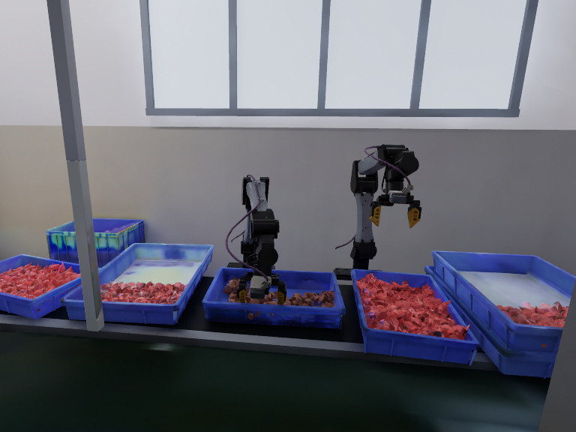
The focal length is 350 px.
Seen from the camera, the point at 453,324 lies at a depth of one hundred one centimetres.
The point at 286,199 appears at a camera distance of two hundred fifty-five centimetres.
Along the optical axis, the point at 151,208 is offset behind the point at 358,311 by one hundred fifty-seven centimetres.
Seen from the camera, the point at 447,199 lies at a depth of two hundred fifty-one centimetres.
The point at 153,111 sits two hundred thirty-nine centimetres from the camera.
